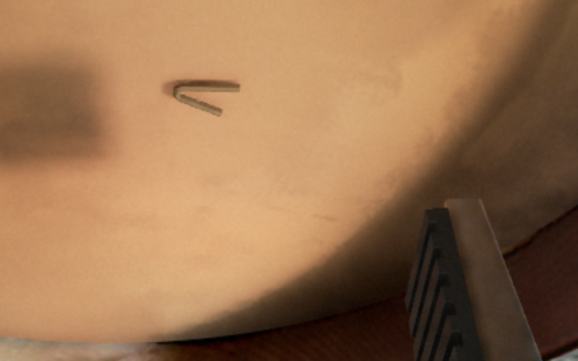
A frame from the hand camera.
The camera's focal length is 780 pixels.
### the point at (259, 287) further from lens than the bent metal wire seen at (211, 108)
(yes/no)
Yes

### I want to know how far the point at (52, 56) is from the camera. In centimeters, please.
Approximately 12.6 cm.

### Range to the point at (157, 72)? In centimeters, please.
The point at (157, 72) sits about 12.9 cm away.

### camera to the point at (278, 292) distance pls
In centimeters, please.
Its depth is about 17.6 cm.

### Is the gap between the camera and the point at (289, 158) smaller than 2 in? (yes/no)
No

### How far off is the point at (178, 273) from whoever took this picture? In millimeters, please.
Around 170 mm.

